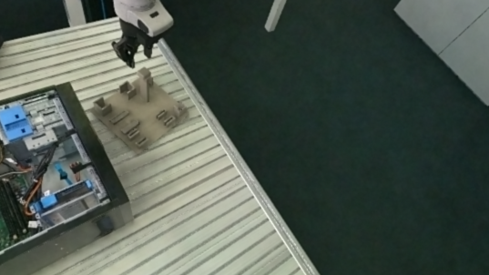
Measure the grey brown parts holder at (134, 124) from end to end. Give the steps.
Actual span ≈ 20.8 cm
Endpoints: (120, 85), (161, 137)
Span in pixels = √((161 - 120)² + (137 - 85)²) = 66 px
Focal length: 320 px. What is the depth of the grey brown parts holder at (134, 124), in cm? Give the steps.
Depth = focal length × actual span / span in pixels = 320 × 20.8 / 66 = 100.8 cm
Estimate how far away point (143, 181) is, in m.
0.932
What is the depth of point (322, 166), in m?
2.063
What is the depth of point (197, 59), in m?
2.212
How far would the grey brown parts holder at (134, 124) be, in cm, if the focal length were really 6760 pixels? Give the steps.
Depth = focal length × actual span / span in pixels = 6760 × 20.8 / 66 = 2130.4 cm
